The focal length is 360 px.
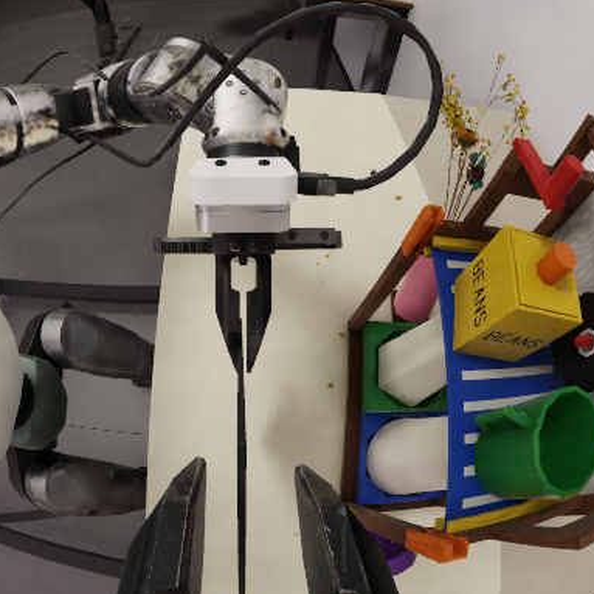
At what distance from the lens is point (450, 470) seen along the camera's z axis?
18.6 centimetres

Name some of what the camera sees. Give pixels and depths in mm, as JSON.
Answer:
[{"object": "yellow lid", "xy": [540, 256], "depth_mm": 174}, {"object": "carrier", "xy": [571, 196], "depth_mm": 197}, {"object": "sign board", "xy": [239, 456], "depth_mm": 110}, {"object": "bean canister", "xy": [483, 295], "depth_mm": 195}, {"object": "flower bouquet", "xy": [448, 110], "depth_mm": 367}, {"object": "jug", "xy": [514, 438], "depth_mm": 159}]

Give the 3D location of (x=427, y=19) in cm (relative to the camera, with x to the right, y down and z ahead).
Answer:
(52.0, -94.7, 96.9)

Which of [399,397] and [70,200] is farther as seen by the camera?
[70,200]

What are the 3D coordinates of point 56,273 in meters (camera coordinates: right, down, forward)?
(-0.920, -0.052, 1.180)

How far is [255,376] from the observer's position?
38.7 cm

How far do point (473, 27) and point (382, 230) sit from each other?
820 millimetres

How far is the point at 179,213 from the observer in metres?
0.460

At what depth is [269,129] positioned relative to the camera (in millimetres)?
202

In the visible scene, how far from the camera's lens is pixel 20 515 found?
2.639ft

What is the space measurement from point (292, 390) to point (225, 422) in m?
0.078

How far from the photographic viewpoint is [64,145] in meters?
1.454

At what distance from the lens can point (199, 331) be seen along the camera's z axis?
398mm

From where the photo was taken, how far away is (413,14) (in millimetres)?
1045

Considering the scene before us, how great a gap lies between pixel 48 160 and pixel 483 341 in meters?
1.921

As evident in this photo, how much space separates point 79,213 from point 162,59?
4.591ft

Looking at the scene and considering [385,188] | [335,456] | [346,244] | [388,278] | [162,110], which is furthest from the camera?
[385,188]

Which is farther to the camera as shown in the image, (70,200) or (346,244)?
(70,200)
